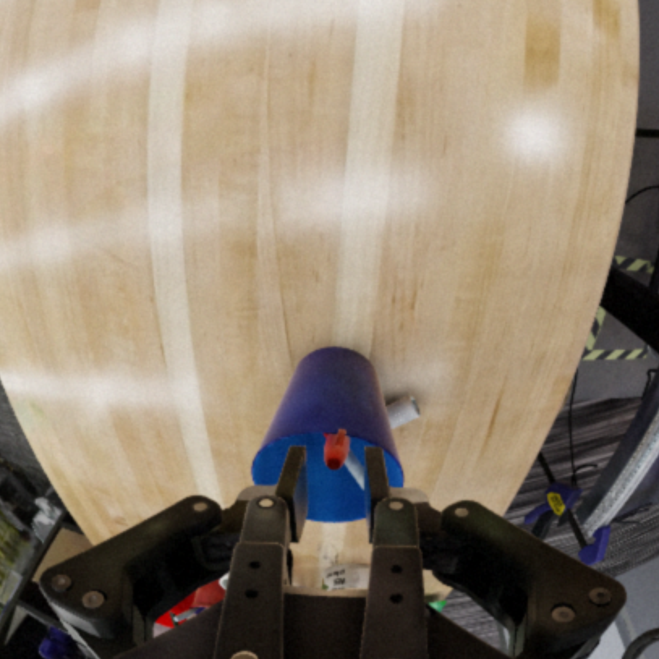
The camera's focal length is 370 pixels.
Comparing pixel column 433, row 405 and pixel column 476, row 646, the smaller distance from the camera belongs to pixel column 476, row 646.
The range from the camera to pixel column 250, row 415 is 29.9 cm.
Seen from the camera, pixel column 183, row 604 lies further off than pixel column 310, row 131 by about 22.6 cm.
